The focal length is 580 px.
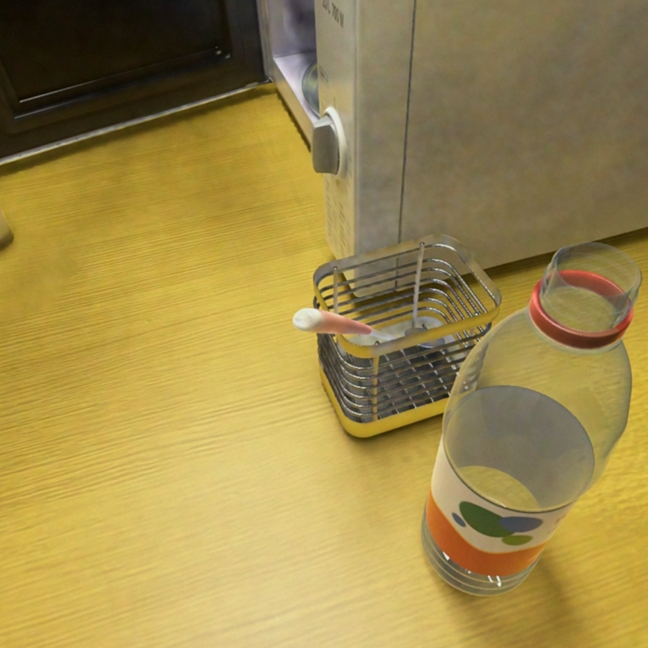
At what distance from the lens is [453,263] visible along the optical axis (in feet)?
1.547

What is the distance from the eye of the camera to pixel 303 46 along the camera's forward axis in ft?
2.327

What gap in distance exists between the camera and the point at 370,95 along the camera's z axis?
34.6 centimetres

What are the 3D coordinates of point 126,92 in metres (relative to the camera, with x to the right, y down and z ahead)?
(-0.224, -0.262, 0.662)

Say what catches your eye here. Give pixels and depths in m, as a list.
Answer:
- clear plastic bottle [536,392]: 0.195 m
- silver wire utensil basket [354,377]: 0.349 m

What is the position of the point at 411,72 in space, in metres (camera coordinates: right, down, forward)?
(0.051, -0.147, 0.343)

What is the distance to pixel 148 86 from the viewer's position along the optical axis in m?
0.671

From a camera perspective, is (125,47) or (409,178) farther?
(125,47)

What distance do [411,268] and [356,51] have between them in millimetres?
180

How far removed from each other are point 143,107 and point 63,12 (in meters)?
0.123

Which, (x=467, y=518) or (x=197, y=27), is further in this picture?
(x=197, y=27)

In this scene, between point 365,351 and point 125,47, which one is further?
point 125,47

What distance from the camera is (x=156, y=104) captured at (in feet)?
2.260

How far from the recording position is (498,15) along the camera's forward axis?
0.334 meters

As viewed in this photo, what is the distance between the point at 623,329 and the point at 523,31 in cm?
24.2

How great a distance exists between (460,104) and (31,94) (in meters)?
0.483

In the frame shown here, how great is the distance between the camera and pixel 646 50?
1.254 feet

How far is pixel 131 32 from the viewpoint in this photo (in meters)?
0.632
